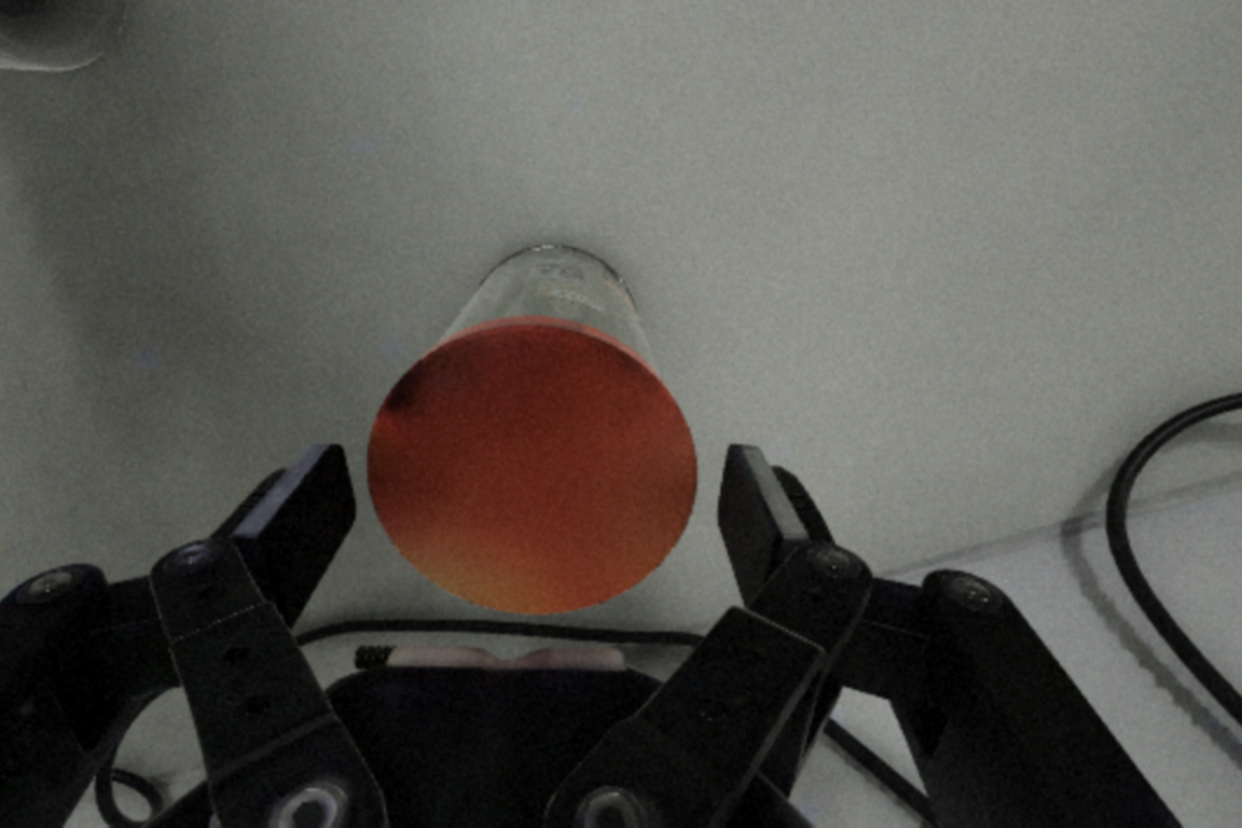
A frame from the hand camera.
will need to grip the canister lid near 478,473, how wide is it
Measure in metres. The estimated width of the canister lid near 478,473 is 0.076 m.
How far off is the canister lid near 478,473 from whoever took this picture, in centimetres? The canister lid near 478,473 is at a depth of 13.5 cm.
